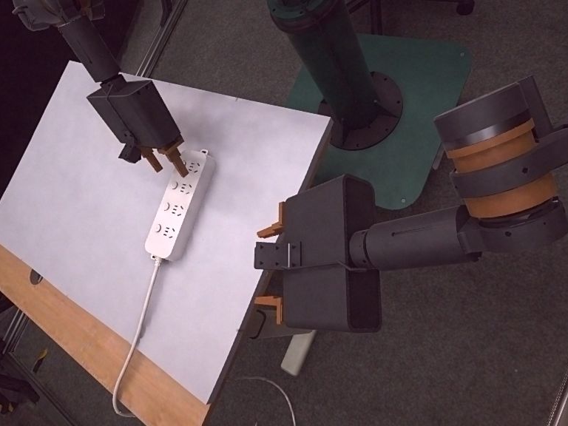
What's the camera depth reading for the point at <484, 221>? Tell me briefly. Looks like 230 millimetres.
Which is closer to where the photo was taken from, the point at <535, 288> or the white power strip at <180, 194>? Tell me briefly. It looks like the white power strip at <180, 194> is nearer.
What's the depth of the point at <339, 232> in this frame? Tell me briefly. I'd estimate 322 millimetres.
